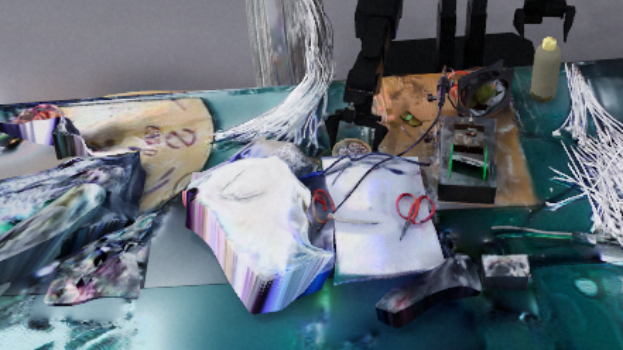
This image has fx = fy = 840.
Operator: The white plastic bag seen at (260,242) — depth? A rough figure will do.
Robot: Around 1.7 meters
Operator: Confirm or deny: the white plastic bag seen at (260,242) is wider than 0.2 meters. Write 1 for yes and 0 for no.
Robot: 1
